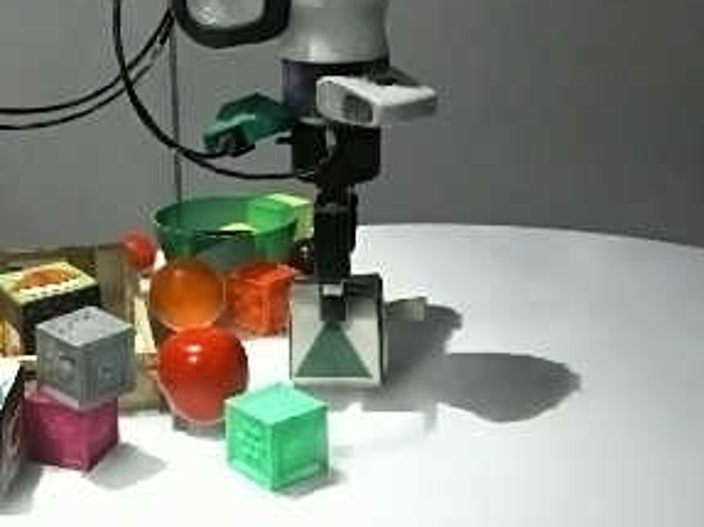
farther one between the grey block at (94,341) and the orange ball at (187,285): the orange ball
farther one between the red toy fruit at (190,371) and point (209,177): point (209,177)
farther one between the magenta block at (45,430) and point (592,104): point (592,104)
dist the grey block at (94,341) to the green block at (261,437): 13.8 centimeters
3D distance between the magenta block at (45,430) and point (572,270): 66.1 centimeters
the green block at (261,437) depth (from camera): 89.6 centimeters
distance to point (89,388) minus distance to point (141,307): -20.8 centimeters
